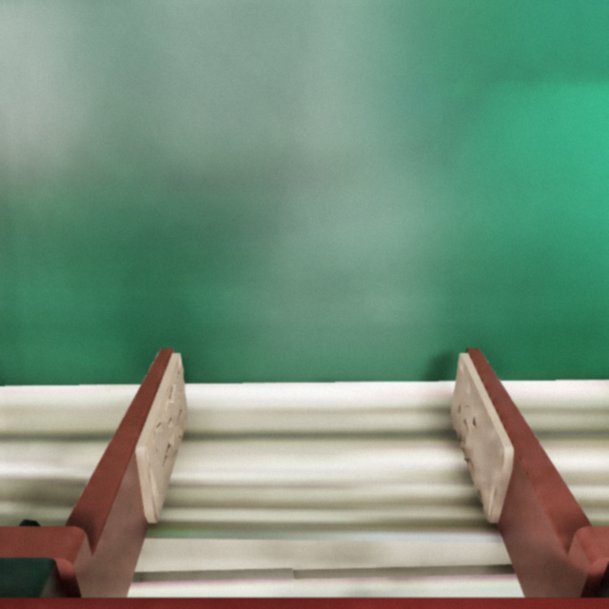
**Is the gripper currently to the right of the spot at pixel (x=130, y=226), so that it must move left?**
Yes

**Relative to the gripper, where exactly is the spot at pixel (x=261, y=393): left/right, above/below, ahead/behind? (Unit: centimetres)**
1.8 centimeters to the left; 1.1 centimeters down; 1.1 centimeters forward

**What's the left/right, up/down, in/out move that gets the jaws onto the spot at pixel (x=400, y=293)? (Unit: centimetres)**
2.3 centimeters to the right; 2.1 centimeters up; 1.5 centimeters forward

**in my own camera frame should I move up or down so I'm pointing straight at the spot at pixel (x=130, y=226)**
Up

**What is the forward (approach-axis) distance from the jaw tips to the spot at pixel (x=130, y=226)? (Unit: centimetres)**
Roughly 1.5 centimeters

